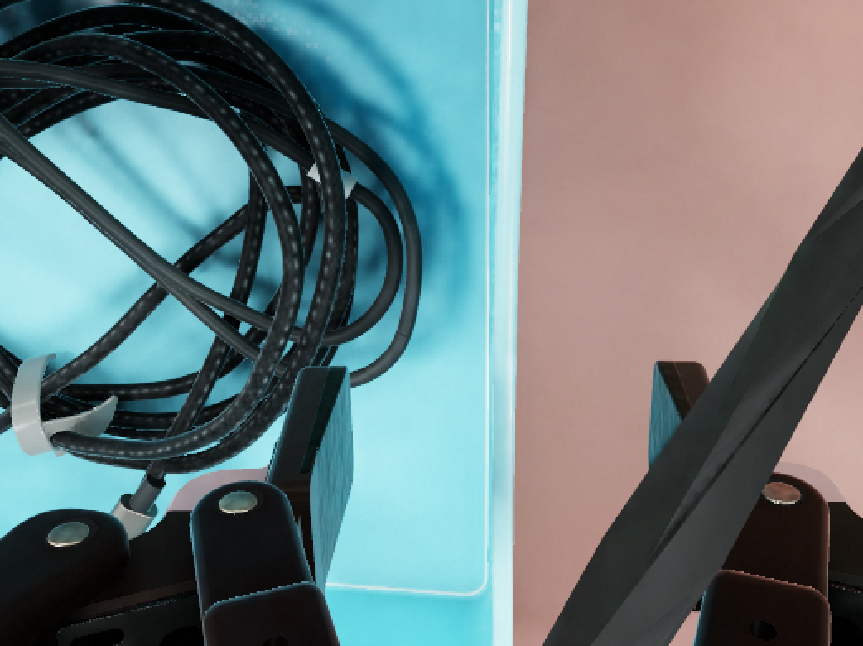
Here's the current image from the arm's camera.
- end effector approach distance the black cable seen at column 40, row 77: 7 centimetres.
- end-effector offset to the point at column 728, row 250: 6 centimetres right, 0 centimetres up and 9 centimetres forward.
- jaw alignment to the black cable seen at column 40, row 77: 10 centimetres left and 5 centimetres up.
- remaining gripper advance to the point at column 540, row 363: 9 centimetres.
